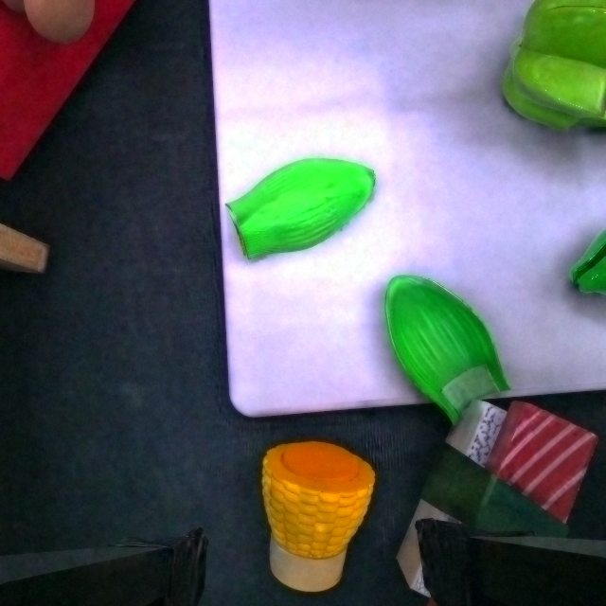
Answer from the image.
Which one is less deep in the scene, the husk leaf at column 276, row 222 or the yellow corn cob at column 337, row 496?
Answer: The yellow corn cob, it seems.
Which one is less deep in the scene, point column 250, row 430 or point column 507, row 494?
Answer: Point column 507, row 494, it seems.
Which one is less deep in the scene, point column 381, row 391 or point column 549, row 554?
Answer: Point column 549, row 554, it seems.
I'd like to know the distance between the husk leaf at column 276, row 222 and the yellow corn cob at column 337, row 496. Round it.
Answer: roughly 4 inches
